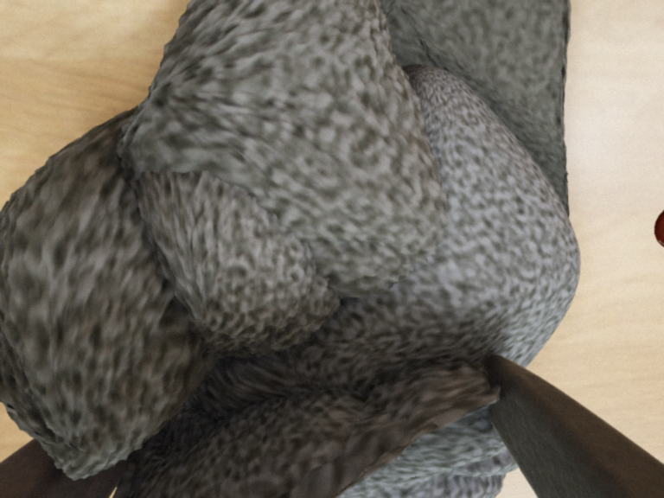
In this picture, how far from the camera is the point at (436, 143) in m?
0.096 m
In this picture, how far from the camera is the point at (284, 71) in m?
0.074 m
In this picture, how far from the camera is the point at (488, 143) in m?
0.101 m
